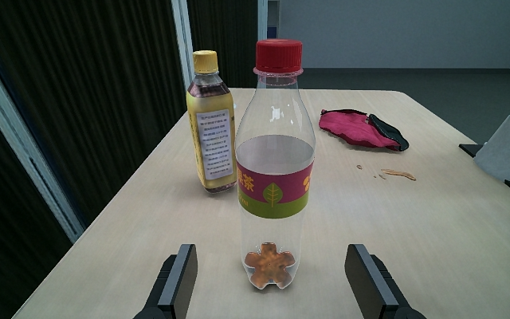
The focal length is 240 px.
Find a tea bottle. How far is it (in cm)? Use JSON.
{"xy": [216, 171], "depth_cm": 35.6}
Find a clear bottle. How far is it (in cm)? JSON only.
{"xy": [264, 202], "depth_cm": 18.0}
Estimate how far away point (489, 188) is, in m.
0.392
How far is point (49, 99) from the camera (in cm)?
60.9
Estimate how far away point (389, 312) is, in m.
0.098
